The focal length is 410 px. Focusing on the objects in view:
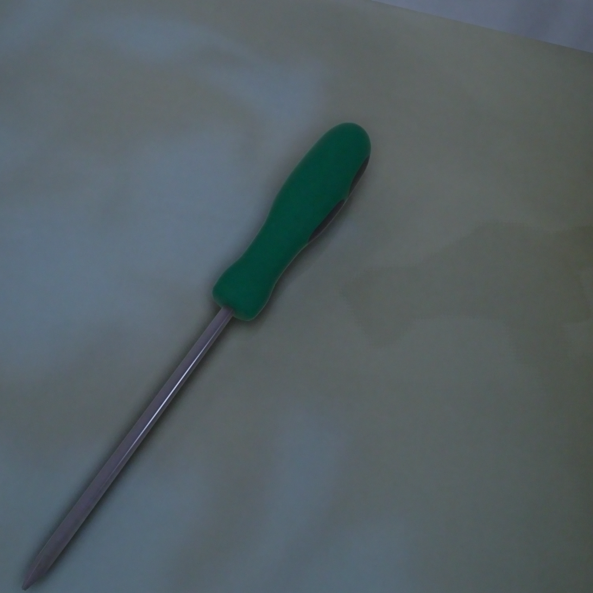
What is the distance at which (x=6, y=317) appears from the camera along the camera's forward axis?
0.148 metres

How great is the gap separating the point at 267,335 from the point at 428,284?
0.250 ft

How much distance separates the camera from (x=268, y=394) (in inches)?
5.83

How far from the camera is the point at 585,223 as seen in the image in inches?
8.31

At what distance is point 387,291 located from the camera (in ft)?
0.575

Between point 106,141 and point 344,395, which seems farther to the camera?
point 106,141

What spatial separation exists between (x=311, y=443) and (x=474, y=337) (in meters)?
0.083

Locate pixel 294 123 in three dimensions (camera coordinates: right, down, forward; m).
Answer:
(-0.001, -0.091, 0.215)

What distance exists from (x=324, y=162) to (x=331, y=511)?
0.128m

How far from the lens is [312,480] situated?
0.137m

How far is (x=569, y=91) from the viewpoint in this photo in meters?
0.265

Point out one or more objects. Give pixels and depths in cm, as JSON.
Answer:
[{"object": "green screwdriver", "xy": [313, 207], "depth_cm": 15.8}]

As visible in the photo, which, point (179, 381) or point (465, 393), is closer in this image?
point (179, 381)

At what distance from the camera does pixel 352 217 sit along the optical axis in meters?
0.191

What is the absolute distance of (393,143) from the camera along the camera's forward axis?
0.218 meters

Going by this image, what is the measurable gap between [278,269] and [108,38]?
0.179 metres

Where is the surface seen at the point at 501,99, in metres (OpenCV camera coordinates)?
(0.126, -0.121, 0.250)

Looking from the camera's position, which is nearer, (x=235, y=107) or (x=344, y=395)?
(x=344, y=395)
